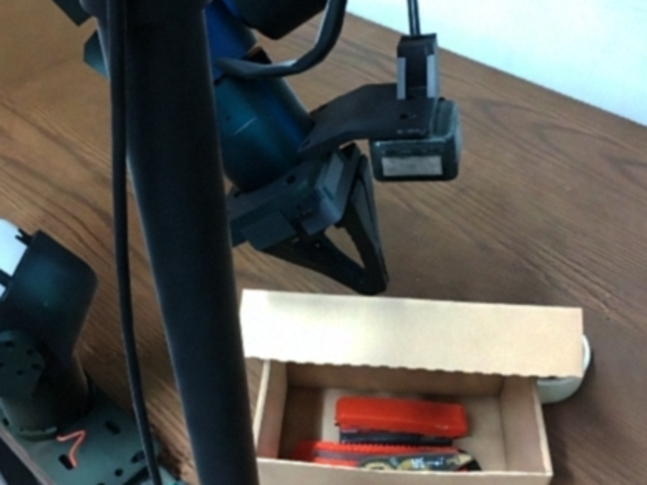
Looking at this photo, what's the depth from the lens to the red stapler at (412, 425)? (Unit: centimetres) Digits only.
54.1
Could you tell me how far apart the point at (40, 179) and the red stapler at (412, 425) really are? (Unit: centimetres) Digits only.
54.4
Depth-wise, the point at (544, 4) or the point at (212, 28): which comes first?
point at (212, 28)
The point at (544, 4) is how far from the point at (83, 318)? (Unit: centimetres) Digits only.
74.6
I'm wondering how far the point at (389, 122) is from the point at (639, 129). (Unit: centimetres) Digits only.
70.6
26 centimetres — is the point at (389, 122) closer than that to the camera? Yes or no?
no
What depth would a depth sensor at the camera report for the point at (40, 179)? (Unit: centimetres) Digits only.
84.4
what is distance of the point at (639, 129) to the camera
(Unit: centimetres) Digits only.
91.8
